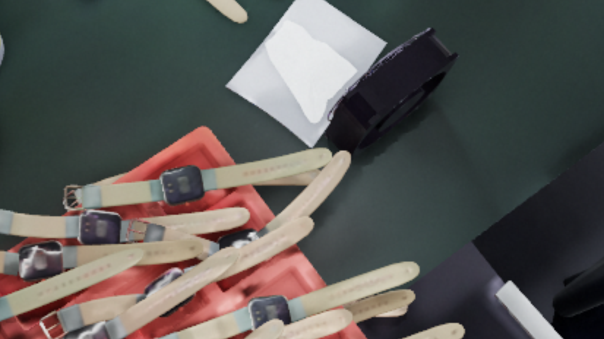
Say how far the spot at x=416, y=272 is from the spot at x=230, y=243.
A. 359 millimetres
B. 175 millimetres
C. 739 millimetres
B.

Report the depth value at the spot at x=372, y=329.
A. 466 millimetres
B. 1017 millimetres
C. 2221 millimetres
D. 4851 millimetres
B.

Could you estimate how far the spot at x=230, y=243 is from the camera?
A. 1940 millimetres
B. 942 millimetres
B.

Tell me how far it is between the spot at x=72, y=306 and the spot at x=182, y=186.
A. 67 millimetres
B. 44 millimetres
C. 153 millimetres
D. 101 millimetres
C.

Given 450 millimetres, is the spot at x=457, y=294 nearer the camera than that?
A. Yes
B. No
B.

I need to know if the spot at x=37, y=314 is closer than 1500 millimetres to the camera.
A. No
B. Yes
B.

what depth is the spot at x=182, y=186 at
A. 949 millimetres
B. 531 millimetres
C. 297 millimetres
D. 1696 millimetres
A.

